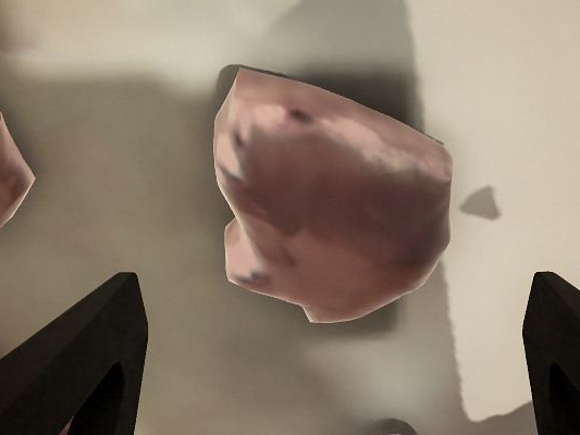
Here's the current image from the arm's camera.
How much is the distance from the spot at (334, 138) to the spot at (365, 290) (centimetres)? The direct distance between the spot at (334, 138) and the spot at (365, 290) works out to 3.3 cm.
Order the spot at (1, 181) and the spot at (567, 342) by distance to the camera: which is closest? From the camera's viewpoint, the closer of the spot at (1, 181) and the spot at (567, 342) is the spot at (567, 342).
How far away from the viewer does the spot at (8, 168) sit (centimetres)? The depth at the spot at (8, 168) is 13.8 cm.
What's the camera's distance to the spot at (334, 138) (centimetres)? The distance between the lens and the spot at (334, 138) is 12.0 cm.
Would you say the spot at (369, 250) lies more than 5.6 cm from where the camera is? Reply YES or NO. YES
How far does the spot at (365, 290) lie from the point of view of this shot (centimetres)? The picture puts the spot at (365, 290) at a depth of 13.6 cm.
